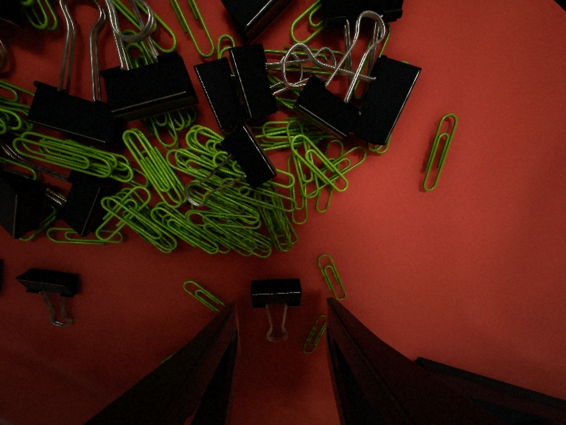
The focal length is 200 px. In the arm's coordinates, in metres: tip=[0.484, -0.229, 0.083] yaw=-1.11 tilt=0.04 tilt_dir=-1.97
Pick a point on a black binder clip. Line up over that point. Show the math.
Black binder clip: pixel (260, 290)
Spot straight below the gripper: (279, 300)
Offset right in the picture ≈ -0.009 m
Offset up in the picture ≈ 0.009 m
Picture right, in the arm's axes = (cos(yaw), sin(yaw)) = (cos(-1.11), sin(-1.11)) = (0.445, -0.896)
Picture up, in the arm's axes = (-sin(yaw), cos(yaw)) = (0.896, 0.445)
Move = offset right * picture right + offset up * picture up = -0.009 * (0.445, -0.896) + 0.009 * (0.896, 0.445) = (0.004, 0.012) m
Goal = tip + move = (0.484, -0.229) + (0.004, 0.012) = (0.488, -0.217) m
Length of the move = sqrt(0.004^2 + 0.012^2) = 0.013 m
Already lined up (within 0.02 m)? 0.013 < 0.02, so yes
